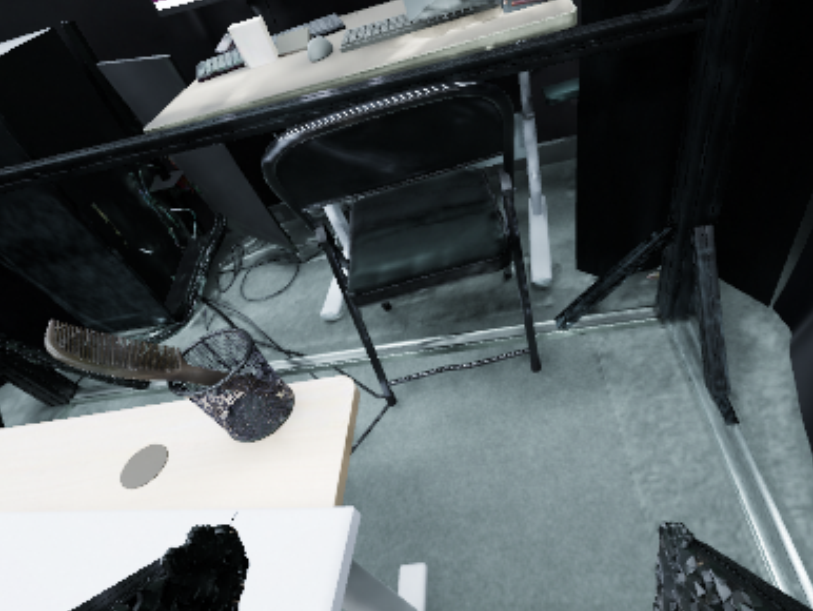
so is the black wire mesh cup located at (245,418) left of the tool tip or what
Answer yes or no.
yes

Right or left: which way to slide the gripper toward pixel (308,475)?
left

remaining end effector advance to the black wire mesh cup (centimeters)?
roughly 33.9 centimeters

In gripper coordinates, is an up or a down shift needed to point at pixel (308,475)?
down

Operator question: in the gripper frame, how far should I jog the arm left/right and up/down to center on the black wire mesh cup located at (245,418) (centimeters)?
left 21.9 centimeters and down 17.5 centimeters

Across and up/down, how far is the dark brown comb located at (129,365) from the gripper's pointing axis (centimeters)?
left 29.9 centimeters and down 10.0 centimeters

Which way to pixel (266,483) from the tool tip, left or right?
left

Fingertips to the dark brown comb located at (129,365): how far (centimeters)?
roughly 44.1 centimeters

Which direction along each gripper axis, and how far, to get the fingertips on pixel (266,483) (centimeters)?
left 19.3 centimeters, down 23.1 centimeters and forward 30.4 centimeters

